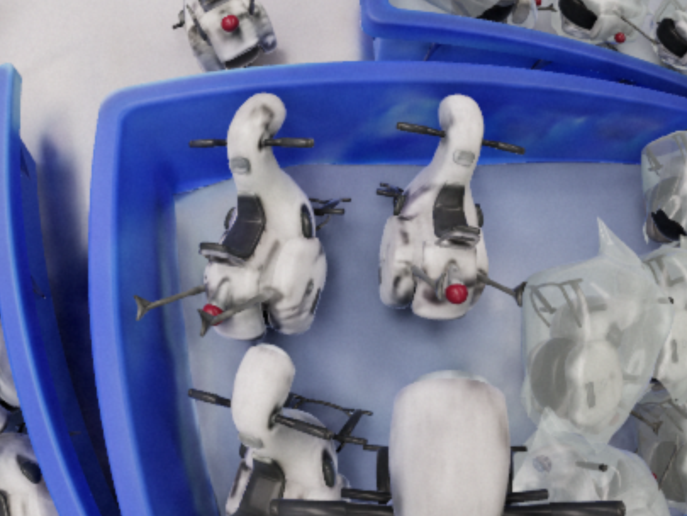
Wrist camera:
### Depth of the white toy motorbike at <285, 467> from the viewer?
I'd estimate 19.6 cm.

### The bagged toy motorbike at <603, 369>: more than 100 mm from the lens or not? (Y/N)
Y

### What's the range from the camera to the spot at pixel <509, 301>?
Close to 29.9 cm.

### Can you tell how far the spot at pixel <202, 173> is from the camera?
I'd estimate 29.4 cm.

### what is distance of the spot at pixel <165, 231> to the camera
Roughly 27.0 cm.

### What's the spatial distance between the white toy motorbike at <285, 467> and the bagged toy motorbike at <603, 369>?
About 18.2 cm apart.

